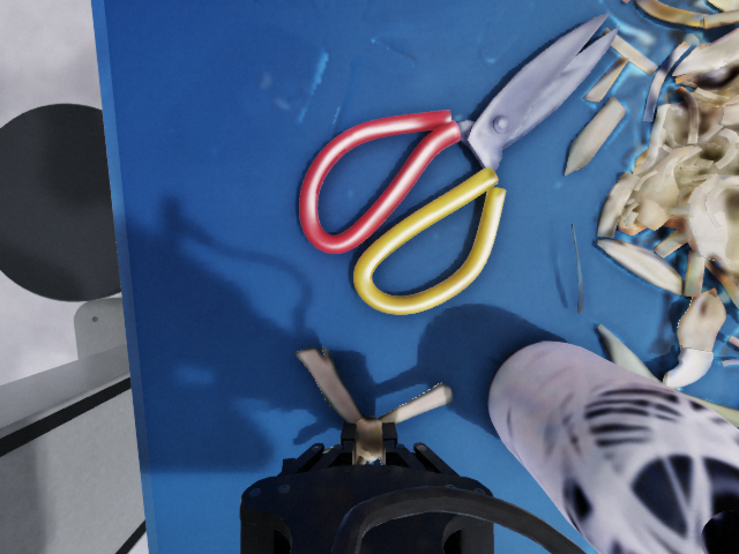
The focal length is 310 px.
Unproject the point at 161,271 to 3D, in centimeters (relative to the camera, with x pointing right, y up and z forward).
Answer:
(-12.8, 0.3, 19.3)

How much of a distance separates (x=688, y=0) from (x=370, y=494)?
1.034 feet

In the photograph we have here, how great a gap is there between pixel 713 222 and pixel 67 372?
0.674 meters

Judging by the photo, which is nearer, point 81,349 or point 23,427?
point 23,427

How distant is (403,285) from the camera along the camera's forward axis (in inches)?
7.59

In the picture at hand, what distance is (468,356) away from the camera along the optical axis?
0.195 meters

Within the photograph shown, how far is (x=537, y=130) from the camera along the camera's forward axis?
189mm

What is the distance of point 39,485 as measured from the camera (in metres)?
0.295

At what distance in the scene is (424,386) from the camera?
19.6 centimetres

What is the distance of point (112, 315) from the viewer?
26.55 inches

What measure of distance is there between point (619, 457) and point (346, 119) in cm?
20.2

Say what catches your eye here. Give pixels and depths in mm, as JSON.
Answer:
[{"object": "husk offcut", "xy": [579, 152], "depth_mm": 186}, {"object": "husk flake", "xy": [708, 315], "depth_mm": 187}]

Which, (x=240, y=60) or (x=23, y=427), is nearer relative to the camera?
(x=240, y=60)

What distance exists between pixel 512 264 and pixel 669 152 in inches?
4.42

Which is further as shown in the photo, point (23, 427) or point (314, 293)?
point (23, 427)

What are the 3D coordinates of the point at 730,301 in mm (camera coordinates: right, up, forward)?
(223, -15, 193)

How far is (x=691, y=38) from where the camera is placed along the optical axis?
186mm

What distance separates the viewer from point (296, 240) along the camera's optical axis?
19.2 centimetres
